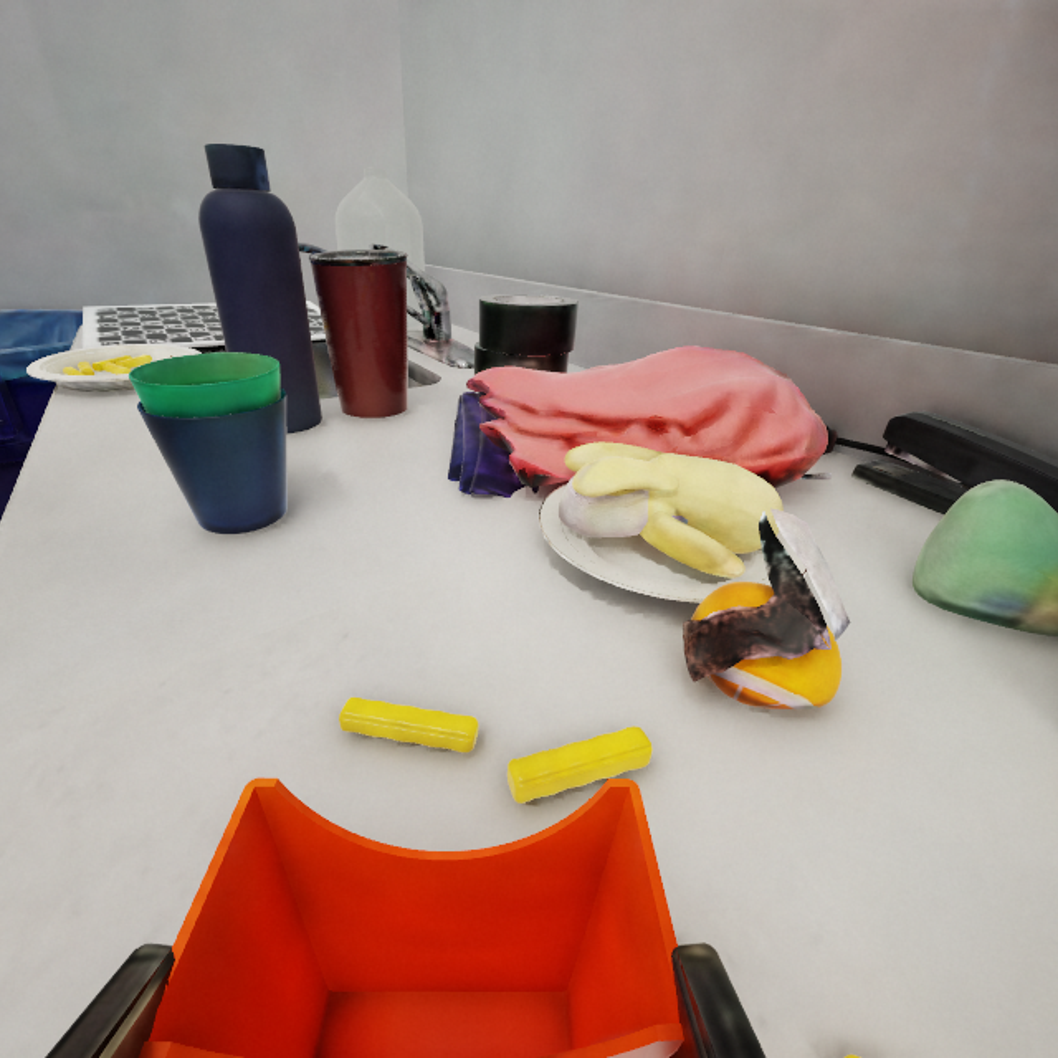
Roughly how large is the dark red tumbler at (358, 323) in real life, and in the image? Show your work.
Real size ≈ 14.1 cm
Edges: (357, 263), (361, 418)
Size in the image = √((361 - 357)² + (418 - 263)²) = 155 px
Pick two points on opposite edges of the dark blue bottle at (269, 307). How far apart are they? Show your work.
Real size ≈ 7.1 cm
Edges: (220, 318), (305, 300)
Size in the image = √((305 - 220)² + (318 - 300)²) = 87 px
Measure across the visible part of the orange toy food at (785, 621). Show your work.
Real size ≈ 6.6 cm
Edges: (732, 697), (827, 563)
Size in the image = √((827 - 732)² + (697 - 563)²) = 164 px
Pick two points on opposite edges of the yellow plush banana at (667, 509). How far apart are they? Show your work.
Real size ≈ 5.7 cm
Edges: (657, 550), (681, 454)
Size in the image = √((681 - 657)² + (550 - 454)²) = 99 px
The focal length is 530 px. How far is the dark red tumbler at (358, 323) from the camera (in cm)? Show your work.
Depth = focal length · real size / size in the image = 530 · 14.1 / 155 = 48.2 cm
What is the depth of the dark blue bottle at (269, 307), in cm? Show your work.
Depth = focal length · real size / size in the image = 530 · 7.1 / 87 = 43.3 cm
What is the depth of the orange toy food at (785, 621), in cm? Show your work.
Depth = focal length · real size / size in the image = 530 · 6.6 / 164 = 21.3 cm
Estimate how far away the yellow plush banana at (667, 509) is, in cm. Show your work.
Depth = focal length · real size / size in the image = 530 · 5.7 / 99 = 30.5 cm
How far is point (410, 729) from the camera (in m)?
0.199
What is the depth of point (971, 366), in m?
0.399
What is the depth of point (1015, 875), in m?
0.168
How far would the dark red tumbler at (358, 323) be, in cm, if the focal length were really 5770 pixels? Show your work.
Depth = focal length · real size / size in the image = 5770 · 14.1 / 155 = 524.9 cm
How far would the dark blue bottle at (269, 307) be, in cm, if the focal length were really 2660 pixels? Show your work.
Depth = focal length · real size / size in the image = 2660 · 7.1 / 87 = 217.1 cm
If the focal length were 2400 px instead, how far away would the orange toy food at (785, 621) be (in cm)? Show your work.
Depth = focal length · real size / size in the image = 2400 · 6.6 / 164 = 96.6 cm
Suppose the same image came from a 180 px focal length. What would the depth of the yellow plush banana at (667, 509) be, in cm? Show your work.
Depth = focal length · real size / size in the image = 180 · 5.7 / 99 = 10.4 cm
